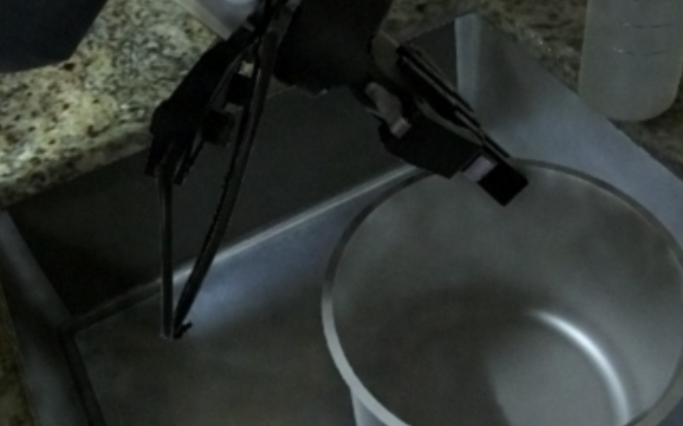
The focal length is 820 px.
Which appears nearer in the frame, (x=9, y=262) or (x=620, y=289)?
(x=620, y=289)

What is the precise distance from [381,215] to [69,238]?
0.26 metres

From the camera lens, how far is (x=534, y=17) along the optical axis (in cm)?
59.5

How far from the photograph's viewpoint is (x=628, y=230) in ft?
1.50

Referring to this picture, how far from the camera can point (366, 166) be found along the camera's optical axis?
70.3 centimetres

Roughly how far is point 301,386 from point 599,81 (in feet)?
0.97

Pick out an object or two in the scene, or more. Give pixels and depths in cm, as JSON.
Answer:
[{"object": "metal inner pot", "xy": [443, 324], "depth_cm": 57.0}]

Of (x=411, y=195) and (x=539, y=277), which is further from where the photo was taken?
(x=539, y=277)

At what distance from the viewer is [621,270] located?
1.581 ft

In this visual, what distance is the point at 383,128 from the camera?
422mm

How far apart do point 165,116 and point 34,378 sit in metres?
0.19

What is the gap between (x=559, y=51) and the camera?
1.856 ft

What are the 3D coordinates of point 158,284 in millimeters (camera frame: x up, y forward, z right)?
(-58, 665, -148)

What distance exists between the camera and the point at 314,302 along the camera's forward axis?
0.64m

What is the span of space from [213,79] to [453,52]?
0.962 ft

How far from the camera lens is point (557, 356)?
544 mm

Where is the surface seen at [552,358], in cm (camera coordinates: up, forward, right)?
(-9.8, 54.4, 14.2)

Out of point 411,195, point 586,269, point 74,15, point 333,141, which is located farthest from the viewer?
point 333,141
